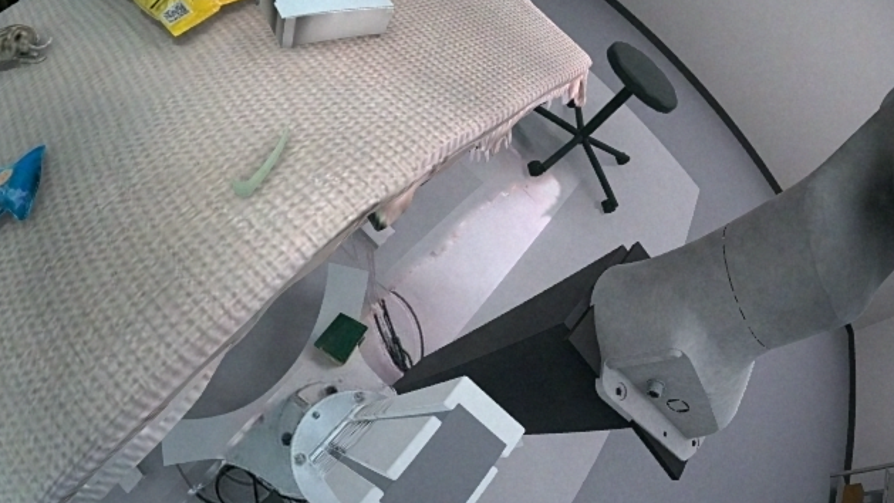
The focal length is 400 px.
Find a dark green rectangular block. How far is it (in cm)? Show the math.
Pixel: (330, 341)
Opposite edges: (327, 355), (353, 318)
Apparent size = √((353 - 327)² + (355 - 318)²) = 45 px
Actual size ≈ 9.7 cm
Distance = focal length · actual size / apparent size = 400 · 9.7 / 45 = 86.2 cm
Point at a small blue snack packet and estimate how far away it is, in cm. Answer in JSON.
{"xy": [19, 192], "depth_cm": 17.4}
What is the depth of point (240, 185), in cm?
25.5
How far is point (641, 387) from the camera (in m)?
0.327
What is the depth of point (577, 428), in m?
0.429
